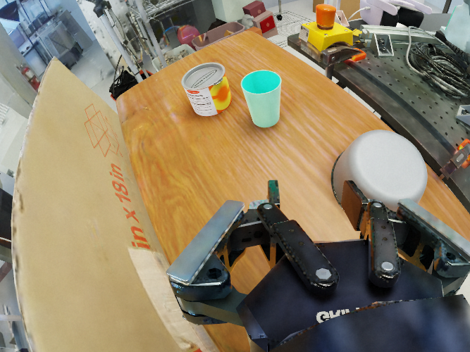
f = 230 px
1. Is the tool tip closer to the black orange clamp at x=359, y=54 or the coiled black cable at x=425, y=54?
The black orange clamp.
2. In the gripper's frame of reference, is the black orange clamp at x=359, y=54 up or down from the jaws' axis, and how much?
5.9in up.
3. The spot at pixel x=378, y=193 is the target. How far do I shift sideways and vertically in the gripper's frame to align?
2.9in to the right, 0.6in down.
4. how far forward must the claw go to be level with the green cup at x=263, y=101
4.7in.
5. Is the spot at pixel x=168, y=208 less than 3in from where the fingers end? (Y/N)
N.
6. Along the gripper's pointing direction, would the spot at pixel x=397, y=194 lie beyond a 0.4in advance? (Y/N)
Y.
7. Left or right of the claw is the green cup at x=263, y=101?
Left.
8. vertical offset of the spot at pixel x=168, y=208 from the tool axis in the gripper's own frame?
2.4in down.
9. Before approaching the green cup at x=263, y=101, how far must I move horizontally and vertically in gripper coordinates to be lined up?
1.5in to the left, 2.3in up.
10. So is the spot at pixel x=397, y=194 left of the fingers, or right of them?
Right.
